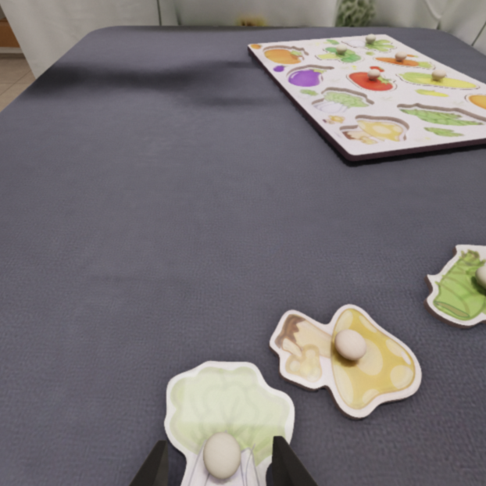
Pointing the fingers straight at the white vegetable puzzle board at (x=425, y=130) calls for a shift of 185 millimetres right and 125 millimetres up.
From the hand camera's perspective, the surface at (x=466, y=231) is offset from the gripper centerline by 52 millimetres up.
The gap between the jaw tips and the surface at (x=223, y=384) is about 31 millimetres.
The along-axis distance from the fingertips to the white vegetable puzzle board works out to 195 millimetres.
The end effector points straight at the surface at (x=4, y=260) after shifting 131 millimetres left and 37 millimetres up.
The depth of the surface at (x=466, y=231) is 189 millimetres.
